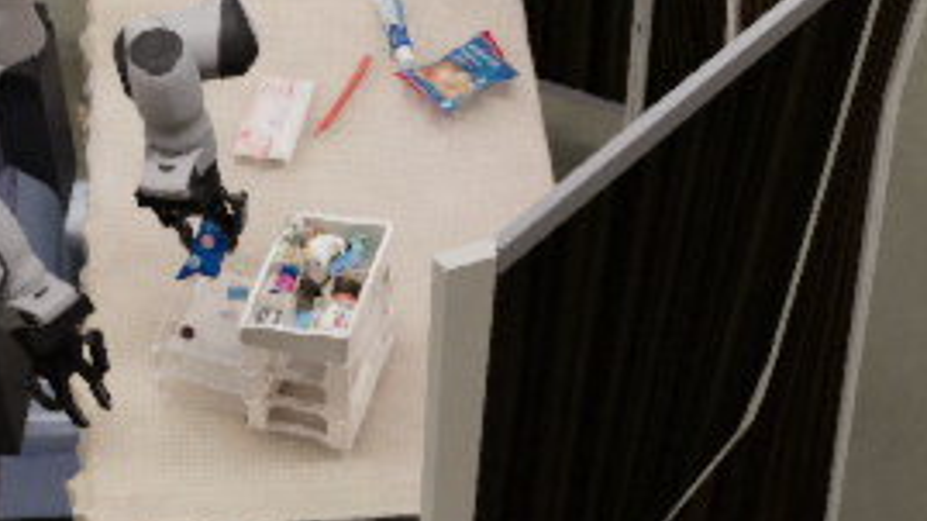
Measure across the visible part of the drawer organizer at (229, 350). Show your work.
Actual size ≈ 31.4 cm
Opposite edges: (179, 289), (392, 342)
Size in pixels = √((392 − 179)² + (342 − 289)²) = 219 px
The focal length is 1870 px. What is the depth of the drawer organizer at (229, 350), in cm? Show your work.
Depth = focal length × actual size / size in pixels = 1870 × 31.4 / 219 = 268.1 cm
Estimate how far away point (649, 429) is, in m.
2.001
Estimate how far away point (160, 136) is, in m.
2.356
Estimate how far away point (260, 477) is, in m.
2.552
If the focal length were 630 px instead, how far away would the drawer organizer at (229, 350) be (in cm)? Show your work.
Depth = focal length × actual size / size in pixels = 630 × 31.4 / 219 = 90.3 cm
